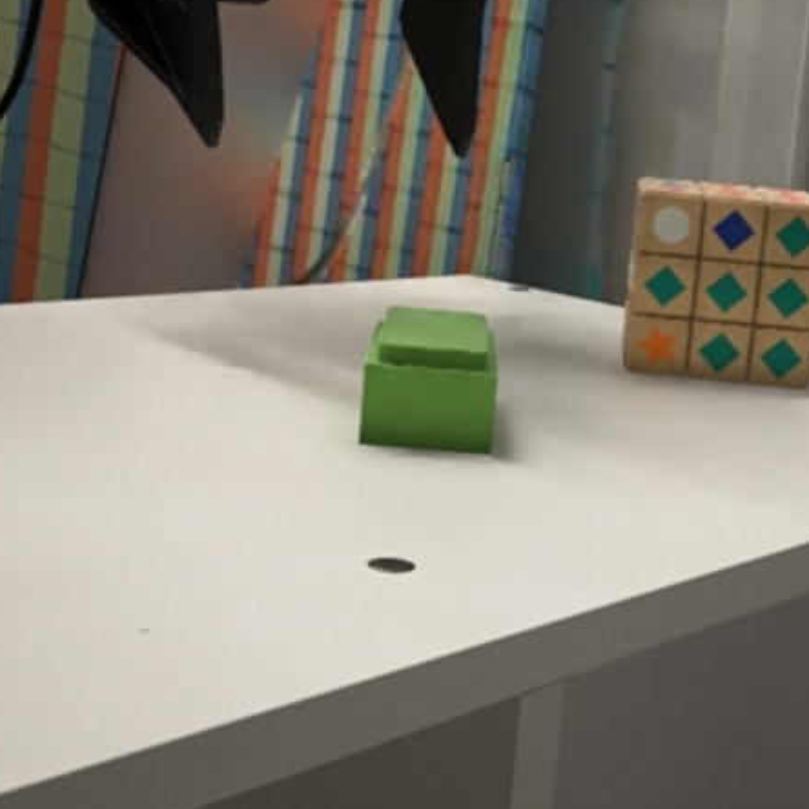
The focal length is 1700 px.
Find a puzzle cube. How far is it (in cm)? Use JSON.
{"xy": [755, 321], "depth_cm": 51.5}
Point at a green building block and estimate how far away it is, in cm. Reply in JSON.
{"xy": [401, 407], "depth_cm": 39.9}
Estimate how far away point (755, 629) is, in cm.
34.4
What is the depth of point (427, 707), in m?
0.269
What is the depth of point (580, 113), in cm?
105.4
